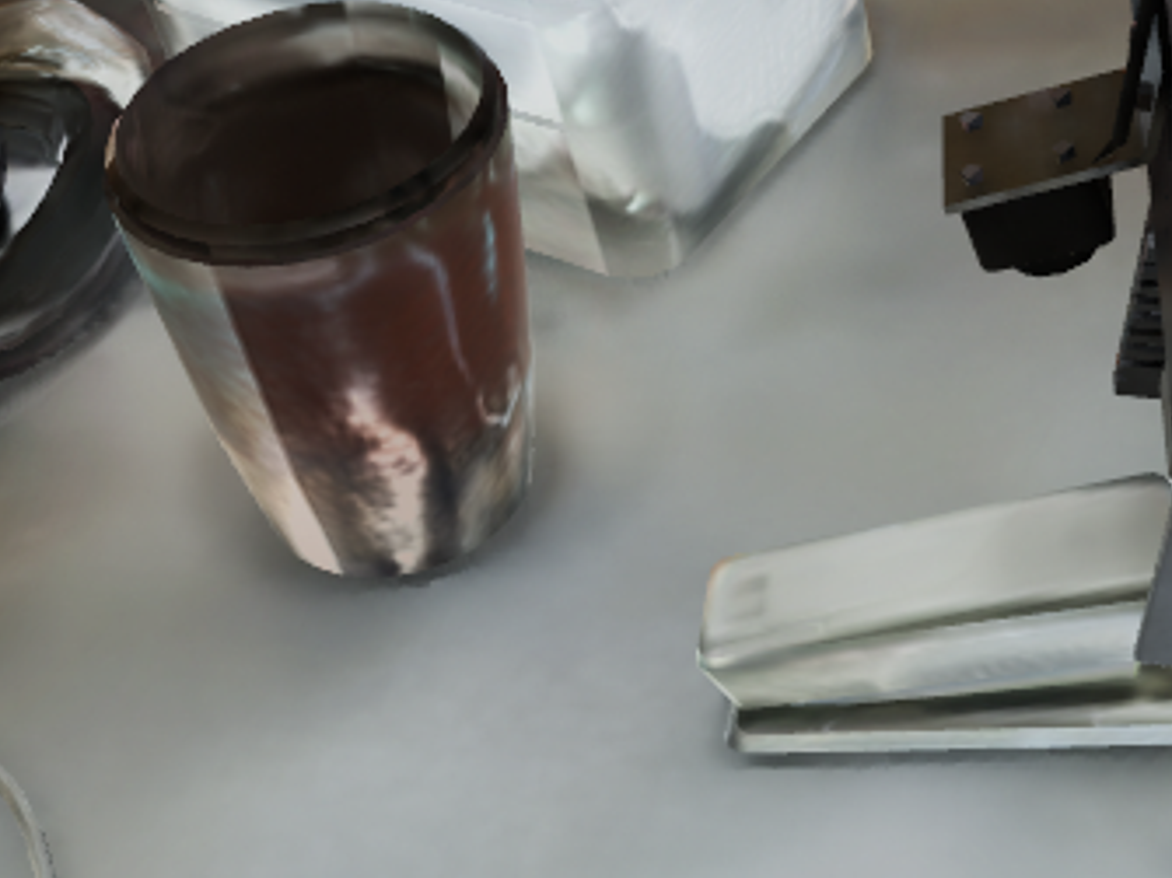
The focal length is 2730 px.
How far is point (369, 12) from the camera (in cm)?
62.3
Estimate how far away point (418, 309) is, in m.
0.583
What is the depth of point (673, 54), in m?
0.679
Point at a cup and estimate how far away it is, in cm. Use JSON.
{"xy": [358, 344], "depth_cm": 58.3}
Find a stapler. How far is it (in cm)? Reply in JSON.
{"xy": [970, 652], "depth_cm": 54.5}
